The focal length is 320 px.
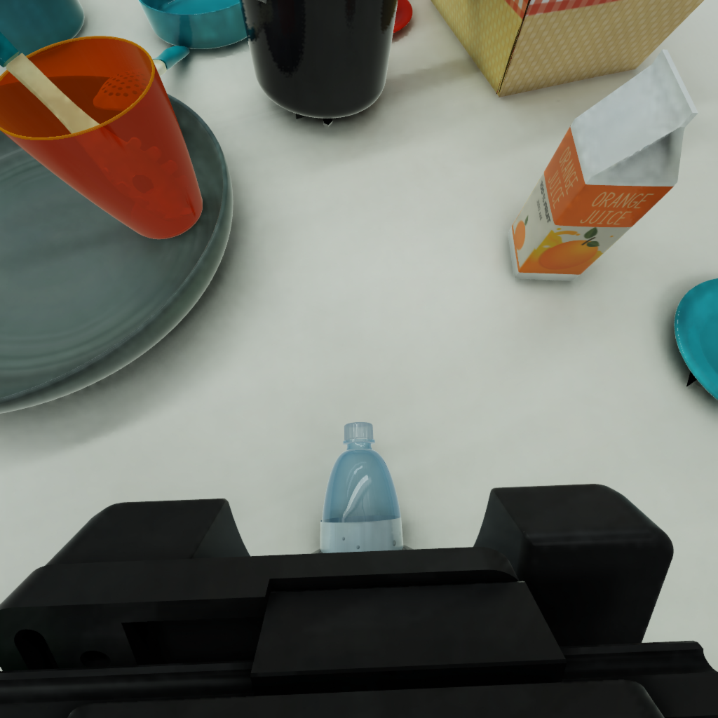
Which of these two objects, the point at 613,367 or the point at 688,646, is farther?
the point at 613,367

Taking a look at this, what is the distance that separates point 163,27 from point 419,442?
0.427 metres

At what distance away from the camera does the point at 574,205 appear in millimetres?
158

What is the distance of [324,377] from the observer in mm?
193

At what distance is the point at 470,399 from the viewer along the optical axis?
188 millimetres

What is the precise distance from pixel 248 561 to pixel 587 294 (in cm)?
25.0

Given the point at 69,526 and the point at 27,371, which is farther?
the point at 27,371

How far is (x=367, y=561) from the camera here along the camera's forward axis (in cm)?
3.8

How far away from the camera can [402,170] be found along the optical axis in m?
0.255

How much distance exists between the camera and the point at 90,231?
22.4 cm

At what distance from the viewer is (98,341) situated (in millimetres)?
194

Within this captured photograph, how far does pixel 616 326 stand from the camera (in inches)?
8.08

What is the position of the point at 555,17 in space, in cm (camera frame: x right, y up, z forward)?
(14.1, 24.5, 23.2)

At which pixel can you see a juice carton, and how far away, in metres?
(575, 188), 0.155 metres

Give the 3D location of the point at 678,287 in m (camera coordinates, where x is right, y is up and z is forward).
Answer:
(0.213, 0.048, 0.216)

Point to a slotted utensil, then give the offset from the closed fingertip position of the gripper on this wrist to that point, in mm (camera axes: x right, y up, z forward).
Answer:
(179, 52), offset (-161, 362, 143)

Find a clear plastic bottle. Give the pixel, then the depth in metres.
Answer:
[365,506], 0.133 metres

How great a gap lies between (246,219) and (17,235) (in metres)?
0.154

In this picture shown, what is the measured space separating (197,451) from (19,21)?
0.421 metres

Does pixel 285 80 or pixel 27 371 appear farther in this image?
pixel 285 80
